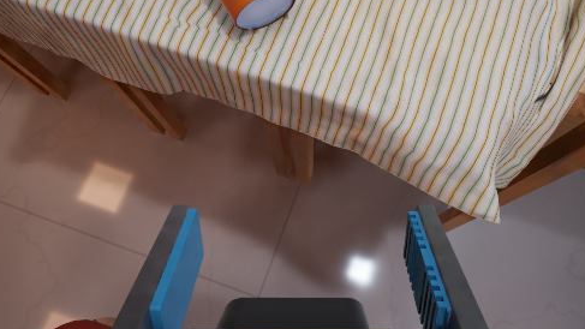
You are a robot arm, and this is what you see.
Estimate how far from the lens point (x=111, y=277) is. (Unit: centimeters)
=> 109.4
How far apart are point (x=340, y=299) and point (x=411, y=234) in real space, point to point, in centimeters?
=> 8.9
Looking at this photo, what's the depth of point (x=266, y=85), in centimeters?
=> 39.7
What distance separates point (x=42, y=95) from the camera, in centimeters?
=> 122.6
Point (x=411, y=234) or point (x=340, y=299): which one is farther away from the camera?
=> point (x=411, y=234)
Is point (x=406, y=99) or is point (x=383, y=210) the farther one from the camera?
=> point (x=383, y=210)
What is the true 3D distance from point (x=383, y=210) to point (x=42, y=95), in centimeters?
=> 91.6
